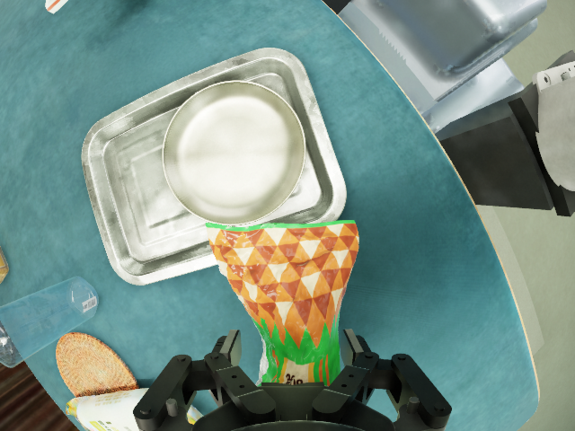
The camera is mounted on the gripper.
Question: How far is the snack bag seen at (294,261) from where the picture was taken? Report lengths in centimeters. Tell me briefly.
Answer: About 16.0 cm.

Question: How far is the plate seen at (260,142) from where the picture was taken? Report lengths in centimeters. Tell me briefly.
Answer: About 26.2 cm.

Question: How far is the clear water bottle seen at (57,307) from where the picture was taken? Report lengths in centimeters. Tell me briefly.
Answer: About 21.2 cm.

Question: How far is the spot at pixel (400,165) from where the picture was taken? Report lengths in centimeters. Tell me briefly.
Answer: About 26.4 cm.

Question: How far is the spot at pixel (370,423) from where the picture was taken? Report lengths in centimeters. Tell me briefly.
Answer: About 9.0 cm.

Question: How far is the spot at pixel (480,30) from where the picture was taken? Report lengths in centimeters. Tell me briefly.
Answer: About 25.4 cm.

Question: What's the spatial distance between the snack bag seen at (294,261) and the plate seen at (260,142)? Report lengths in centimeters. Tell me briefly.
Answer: Just about 14.3 cm.

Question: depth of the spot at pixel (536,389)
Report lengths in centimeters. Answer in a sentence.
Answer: It's 28.2 cm away.

